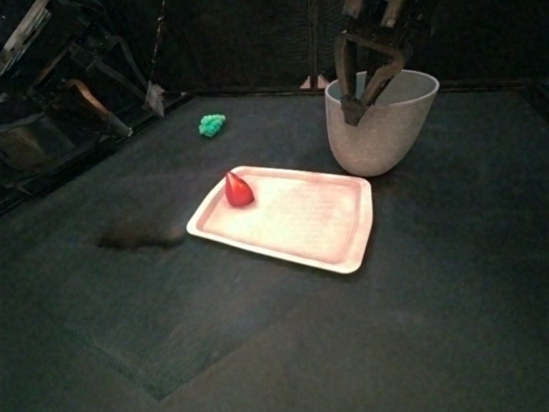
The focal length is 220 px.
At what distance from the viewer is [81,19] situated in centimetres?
17.3

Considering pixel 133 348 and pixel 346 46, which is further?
pixel 133 348

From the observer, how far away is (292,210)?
28.6cm

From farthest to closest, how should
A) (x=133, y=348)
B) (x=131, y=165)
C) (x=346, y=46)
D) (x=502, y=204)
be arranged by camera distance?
(x=131, y=165) → (x=502, y=204) → (x=133, y=348) → (x=346, y=46)

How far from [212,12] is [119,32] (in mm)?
346

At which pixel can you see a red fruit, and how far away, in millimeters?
(238, 188), 287 millimeters

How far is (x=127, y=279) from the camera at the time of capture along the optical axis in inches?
9.90

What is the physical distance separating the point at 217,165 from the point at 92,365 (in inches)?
11.99

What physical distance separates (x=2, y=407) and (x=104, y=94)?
766mm

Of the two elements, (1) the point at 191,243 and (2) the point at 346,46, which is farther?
(1) the point at 191,243

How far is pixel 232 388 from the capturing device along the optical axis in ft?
0.543

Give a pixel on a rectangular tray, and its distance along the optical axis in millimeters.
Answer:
(304, 219), 271 millimeters

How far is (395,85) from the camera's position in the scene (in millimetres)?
298

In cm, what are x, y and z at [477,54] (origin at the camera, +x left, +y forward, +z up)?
(-40.8, 43.6, 30.4)

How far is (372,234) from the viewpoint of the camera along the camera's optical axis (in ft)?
0.795

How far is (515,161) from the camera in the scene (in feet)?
0.947

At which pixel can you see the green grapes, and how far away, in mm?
(211, 129), 467 mm

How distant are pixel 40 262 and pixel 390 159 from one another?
0.483 meters

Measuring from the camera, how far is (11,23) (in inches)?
7.15

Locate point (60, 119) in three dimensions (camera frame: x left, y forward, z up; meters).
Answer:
(0.249, 0.252, 0.100)
